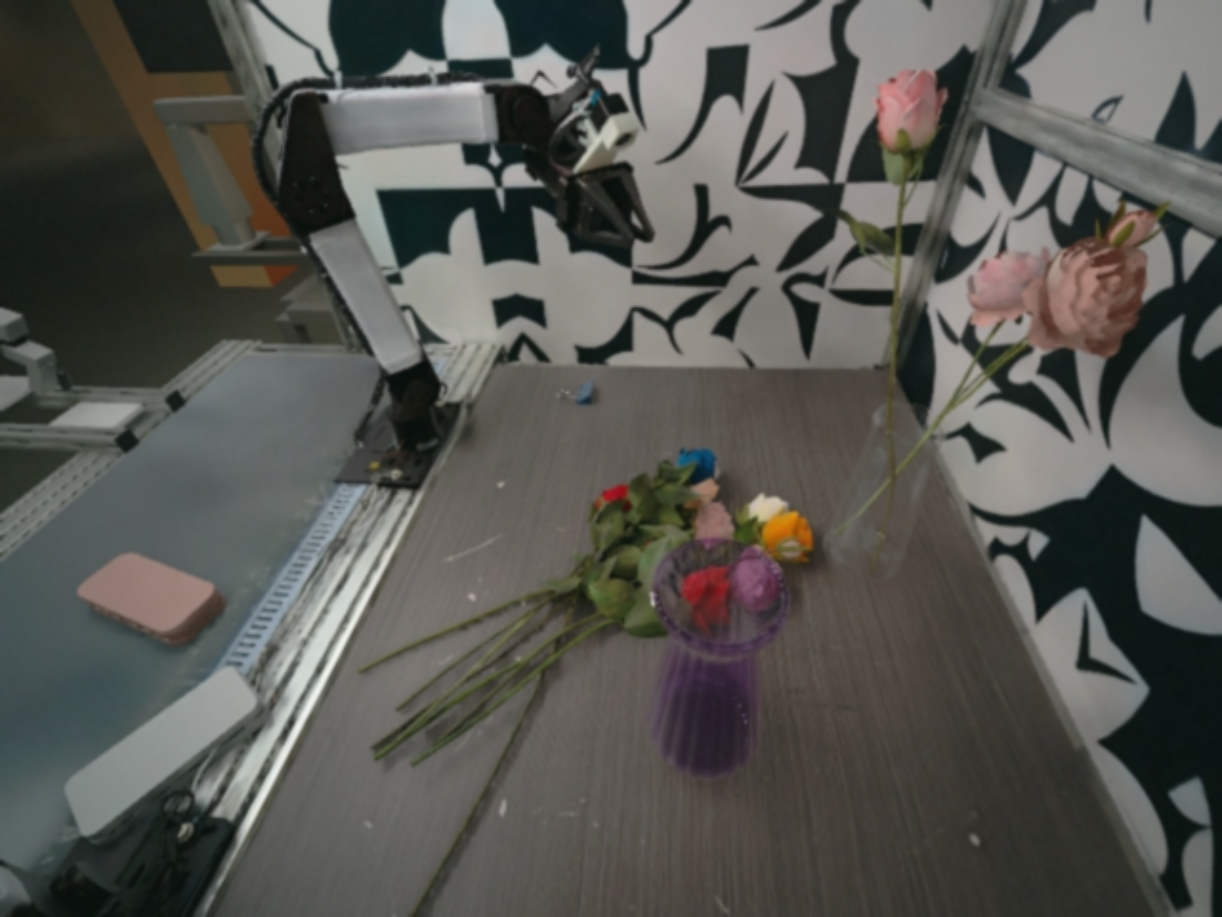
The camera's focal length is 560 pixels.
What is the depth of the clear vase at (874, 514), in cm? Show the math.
Physical size: about 20.6 cm
Endpoints: (853, 576), (914, 403)
Size in the image = sqrt((914 - 853)^2 + (576 - 403)^2) = 183 px
Distance from the camera = focal length * physical size / size in the image = 560 * 20.6 / 183 = 63.0 cm
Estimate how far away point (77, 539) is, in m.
0.749
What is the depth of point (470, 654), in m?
0.581
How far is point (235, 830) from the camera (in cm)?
47.5
